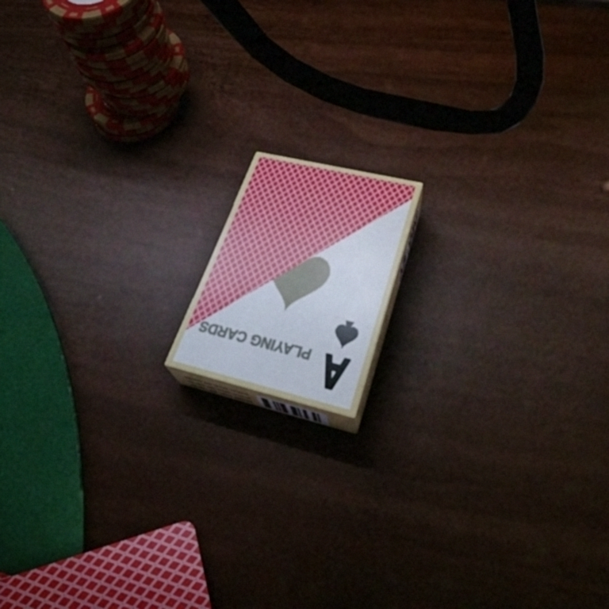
Query: Depth ordering question: the card box at pixel [251, 332] in front of the red poker chip at pixel [153, 69] relative to the camera? Answer yes or no.
Result: yes
Query: The spot at pixel [343, 302]: less than 30 centimeters from camera? Answer yes or no.
Result: yes
Query: Distance of the spot at pixel [105, 66] relative to the card box at pixel [251, 332], in centimeters?
Result: 12.1 centimeters
Query: Depth of the spot at pixel [434, 457] from the viewer, in centimeters?
Result: 20.1 centimeters
Query: Please determine how far apart the red poker chip at pixel [153, 69] and the spot at pixel [118, 340] are. (in centimeters)
Result: 10.9 centimeters
Query: Estimate the extra distance from the camera to the spot at pixel [118, 340] compared with the spot at pixel [457, 489]. (in centimeters)
Result: 3.6 centimeters
Query: Depth reading at the spot at pixel [164, 426], in centimeters?
Result: 21.5 centimeters
Query: Can you tell how far the spot at pixel [557, 69] is from the camera, in centimeters?
Result: 27.1 centimeters
